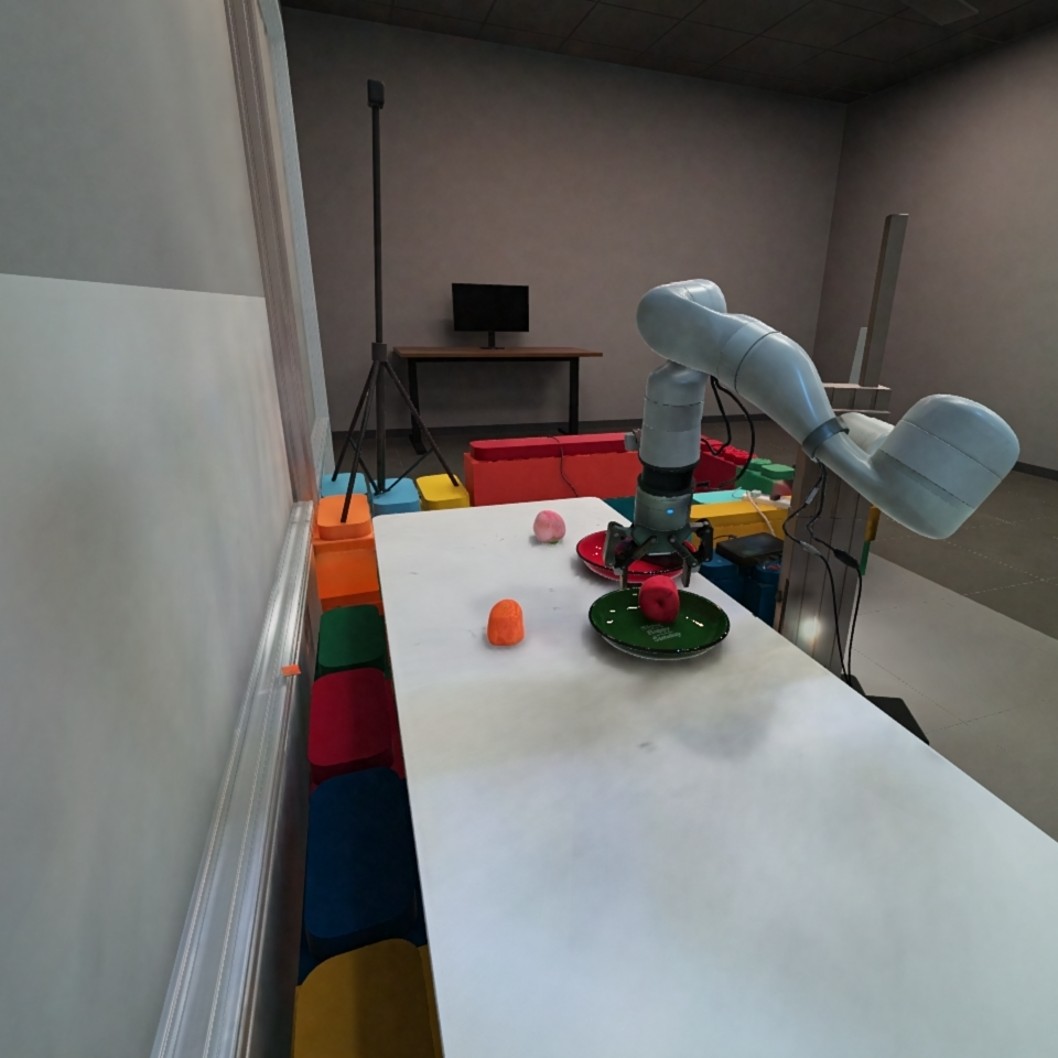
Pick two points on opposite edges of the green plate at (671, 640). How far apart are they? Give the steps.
True size ≈ 21.9 cm
Opposite edges: (588, 618), (729, 629)
Apparent size = √((729 − 588)² + (629 − 618)²) = 141 px
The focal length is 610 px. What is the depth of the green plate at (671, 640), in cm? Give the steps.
Depth = focal length × true size / apparent size = 610 × 21.9 / 141 = 94.7 cm
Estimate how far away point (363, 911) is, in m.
0.746
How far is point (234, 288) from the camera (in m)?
1.139
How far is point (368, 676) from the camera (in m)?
1.221
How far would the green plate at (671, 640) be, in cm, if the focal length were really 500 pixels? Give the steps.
Depth = focal length × true size / apparent size = 500 × 21.9 / 141 = 77.7 cm
